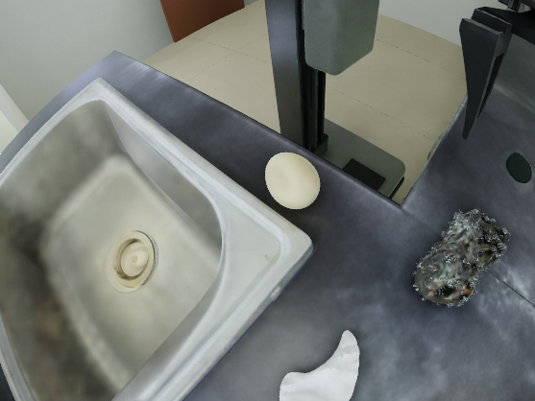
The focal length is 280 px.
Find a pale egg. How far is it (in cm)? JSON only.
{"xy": [294, 171], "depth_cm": 21.7}
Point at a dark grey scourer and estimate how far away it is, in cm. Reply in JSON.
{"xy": [472, 244], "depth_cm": 20.0}
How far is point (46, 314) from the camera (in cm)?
26.7
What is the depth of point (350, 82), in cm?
156.7
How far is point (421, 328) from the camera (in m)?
0.193
